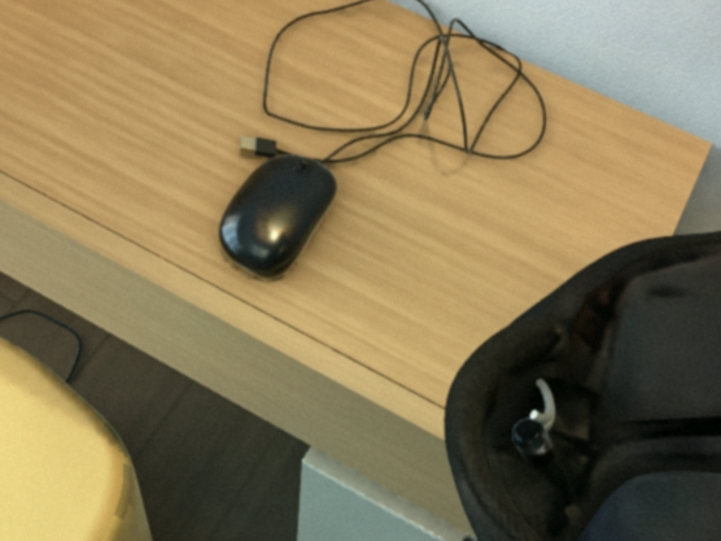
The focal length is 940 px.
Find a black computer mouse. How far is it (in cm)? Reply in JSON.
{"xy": [272, 245], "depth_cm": 68.4}
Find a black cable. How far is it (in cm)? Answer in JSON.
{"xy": [435, 60], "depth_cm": 76.9}
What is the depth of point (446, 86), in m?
0.825
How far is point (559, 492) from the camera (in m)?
0.456
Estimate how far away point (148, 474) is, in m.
1.429
